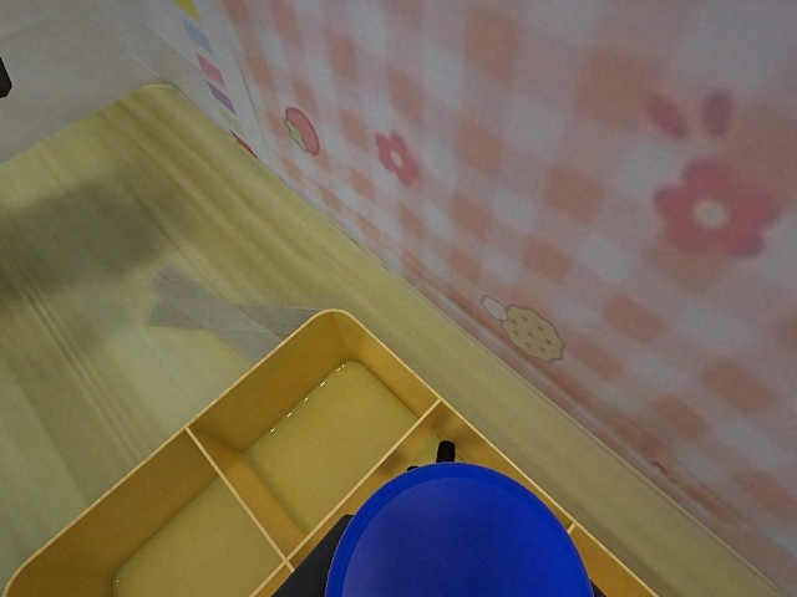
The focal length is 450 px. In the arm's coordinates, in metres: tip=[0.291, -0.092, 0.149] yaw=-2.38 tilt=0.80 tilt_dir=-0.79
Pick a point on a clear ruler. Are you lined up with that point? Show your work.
Clear ruler: pixel (173, 281)
Spot straight below the gripper: (434, 543)
Offset right in the picture ~ -0.224 m
Offset up in the picture ~ 0.181 m
Picture right, in the arm's axes = (cos(yaw), sin(yaw)) = (cos(-2.38), sin(-2.38)) = (-0.724, -0.690)
Picture up, in the arm's axes = (-sin(yaw), cos(yaw)) = (0.690, -0.724)
Move = offset right * picture right + offset up * picture up = -0.224 * (-0.724, -0.690) + 0.181 * (0.690, -0.724) = (0.287, 0.024) m
Goal = tip + move = (0.291, -0.092) + (0.287, 0.024) = (0.578, -0.068) m
Length of the move = sqrt(0.287**2 + 0.024**2) = 0.288 m
Lined up (within 0.02 m)? 0.288 >= 0.02, so no
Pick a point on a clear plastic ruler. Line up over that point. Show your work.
Clear plastic ruler: pixel (285, 320)
Spot straight below the gripper: (434, 543)
Offset right in the picture ~ -0.120 m
Offset up in the picture ~ 0.148 m
Picture right, in the arm's axes = (cos(yaw), sin(yaw)) = (cos(-2.38), sin(-2.38)) = (-0.724, -0.690)
Picture up, in the arm's axes = (-sin(yaw), cos(yaw)) = (0.690, -0.724)
Move = offset right * picture right + offset up * picture up = -0.120 * (-0.724, -0.690) + 0.148 * (0.690, -0.724) = (0.189, -0.024) m
Goal = tip + move = (0.291, -0.092) + (0.189, -0.024) = (0.480, -0.116) m
Length of the move = sqrt(0.189**2 + (-0.024)**2) = 0.191 m
Lined up before the move (within 0.02 m)? 0.191 >= 0.02, so no
